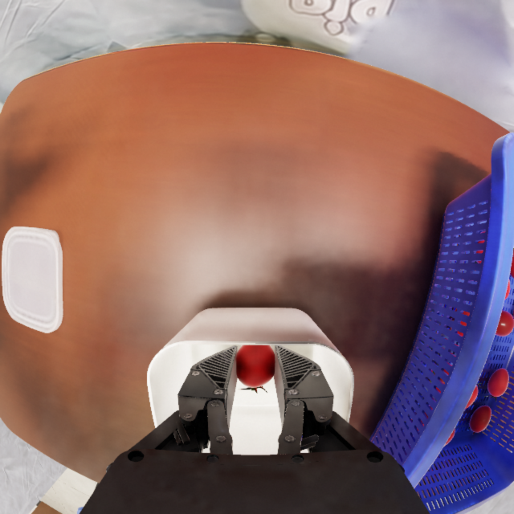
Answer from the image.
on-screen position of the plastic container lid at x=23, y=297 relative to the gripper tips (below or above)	Above
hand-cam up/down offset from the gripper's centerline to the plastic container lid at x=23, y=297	Up 1 in
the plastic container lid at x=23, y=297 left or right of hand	Left
